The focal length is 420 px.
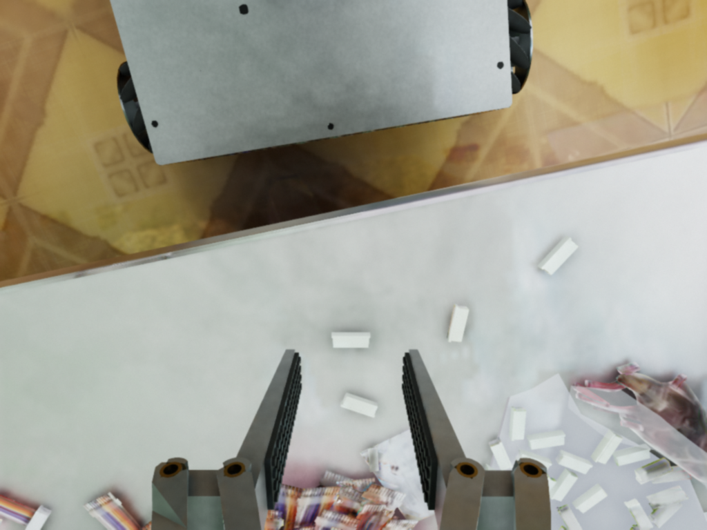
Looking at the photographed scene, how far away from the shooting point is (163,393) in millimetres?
258

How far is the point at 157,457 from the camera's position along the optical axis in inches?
10.68

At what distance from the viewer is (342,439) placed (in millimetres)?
269

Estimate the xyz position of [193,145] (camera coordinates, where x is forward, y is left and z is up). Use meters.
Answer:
(0.644, 0.244, 0.183)

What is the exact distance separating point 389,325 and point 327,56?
501 mm

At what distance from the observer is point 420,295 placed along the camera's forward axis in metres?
0.24

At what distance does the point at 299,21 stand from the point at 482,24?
26.2cm

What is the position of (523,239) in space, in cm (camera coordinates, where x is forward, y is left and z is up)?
(23.5, -9.5, 1.4)

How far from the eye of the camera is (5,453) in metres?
0.27

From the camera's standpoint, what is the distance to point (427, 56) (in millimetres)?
615

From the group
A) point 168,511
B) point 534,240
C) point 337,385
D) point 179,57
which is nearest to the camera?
point 168,511

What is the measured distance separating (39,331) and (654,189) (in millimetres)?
355

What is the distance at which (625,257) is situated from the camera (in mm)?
238

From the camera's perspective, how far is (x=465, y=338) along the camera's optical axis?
0.25m

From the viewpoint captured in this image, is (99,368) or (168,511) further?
(99,368)

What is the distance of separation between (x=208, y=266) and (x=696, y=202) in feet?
0.89

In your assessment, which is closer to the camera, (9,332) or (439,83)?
(9,332)
